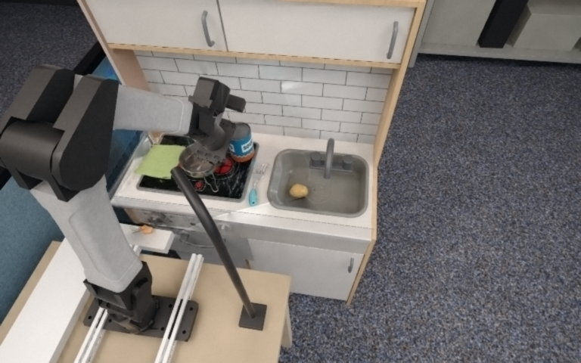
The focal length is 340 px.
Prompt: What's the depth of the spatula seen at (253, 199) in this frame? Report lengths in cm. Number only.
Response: 80.9

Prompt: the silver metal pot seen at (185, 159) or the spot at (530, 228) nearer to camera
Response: silver metal pot seen at (185, 159)

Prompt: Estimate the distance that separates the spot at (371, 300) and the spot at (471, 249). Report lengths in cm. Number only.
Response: 45.1

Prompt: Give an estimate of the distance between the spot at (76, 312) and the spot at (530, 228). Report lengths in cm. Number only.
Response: 152.1

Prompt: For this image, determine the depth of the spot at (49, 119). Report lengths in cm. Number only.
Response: 37.0

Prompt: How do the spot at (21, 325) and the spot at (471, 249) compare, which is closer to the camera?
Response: spot at (21, 325)

